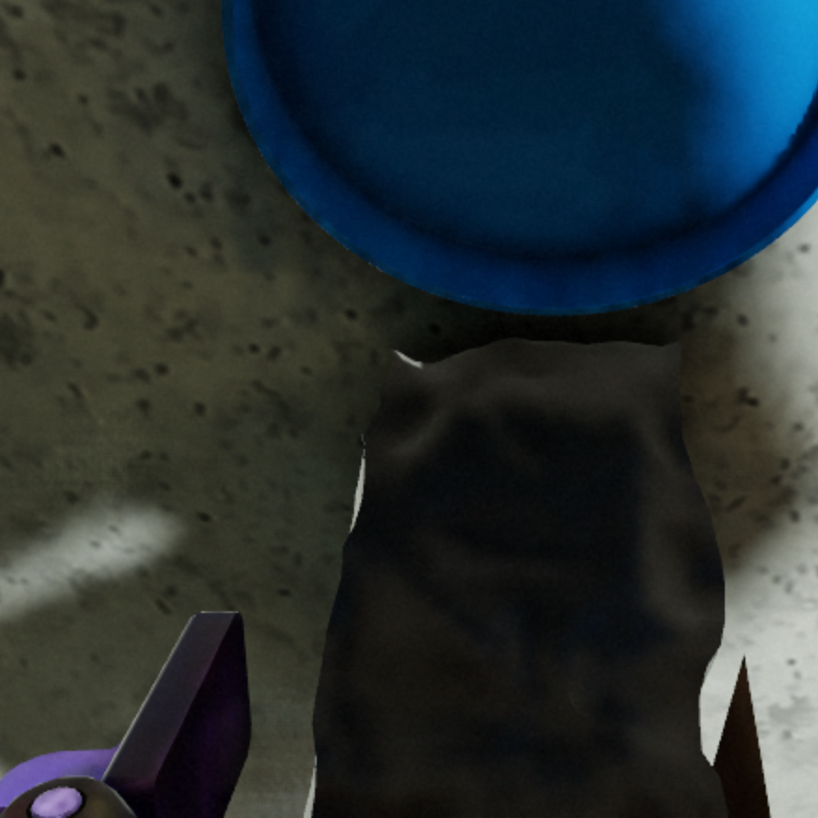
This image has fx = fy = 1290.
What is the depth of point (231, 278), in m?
0.228
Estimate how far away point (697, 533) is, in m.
0.203
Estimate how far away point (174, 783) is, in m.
0.144
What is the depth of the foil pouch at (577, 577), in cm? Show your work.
Real size ≈ 5.8 cm
Edge pixels: (341, 577), (724, 577)
Size in the image = 724 - 341 = 383 px
Distance from the camera = focal length * real size / size in the image = 1290 * 5.8 / 383 = 19.5 cm
